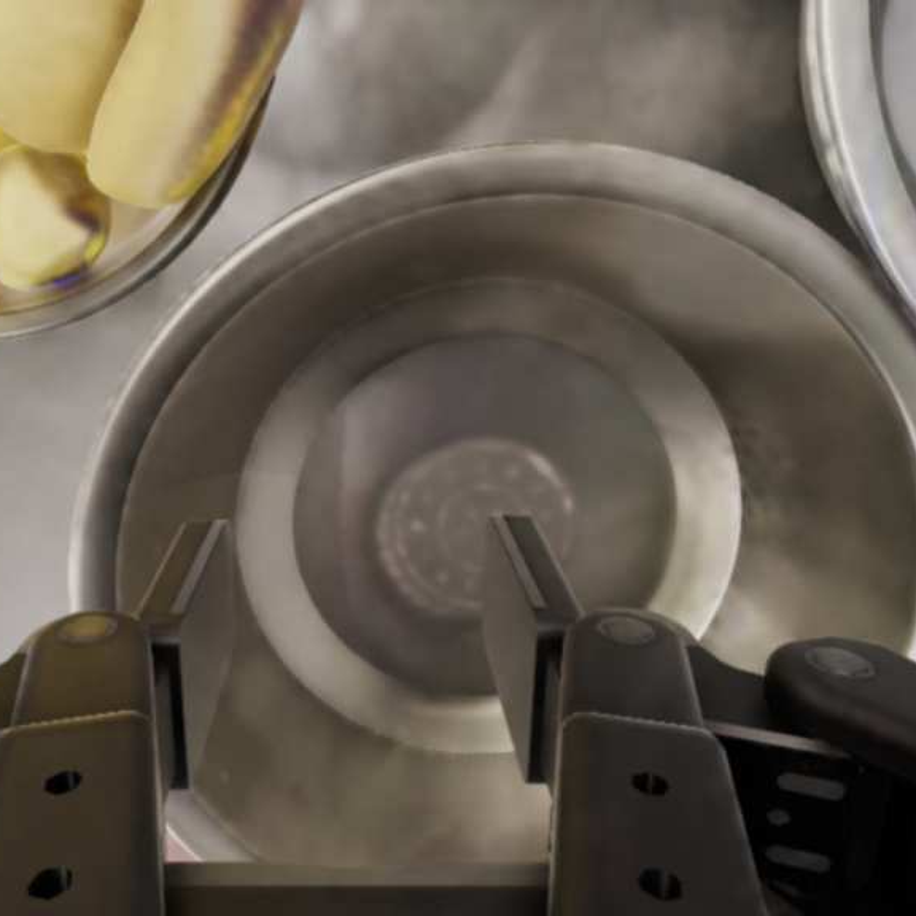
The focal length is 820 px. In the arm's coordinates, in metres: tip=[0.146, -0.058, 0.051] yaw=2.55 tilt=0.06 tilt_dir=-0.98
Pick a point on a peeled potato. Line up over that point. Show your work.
Peeled potato: pixel (169, 72)
Spot straight below the gripper: (381, 401)
Error right in the image ~ -0.046 m
Error up in the image ~ 0.087 m
Image right, in the arm's axes = (cos(yaw), sin(yaw)) = (cos(2.55), sin(2.55)) = (-0.830, 0.558)
Image up, in the arm's axes = (-sin(yaw), cos(yaw)) = (-0.558, -0.830)
Move = error right * image right + error up * image up = -0.046 * (-0.830, 0.558) + 0.087 * (-0.558, -0.830) = (-0.010, -0.098) m
New position = tip + move = (0.146, -0.058) + (-0.010, -0.098) = (0.136, -0.156) m
Distance to move = sqrt((-0.010)**2 + (-0.098)**2) = 0.099 m
Lined up already (within 0.02 m)? 0.099 >= 0.02, so no
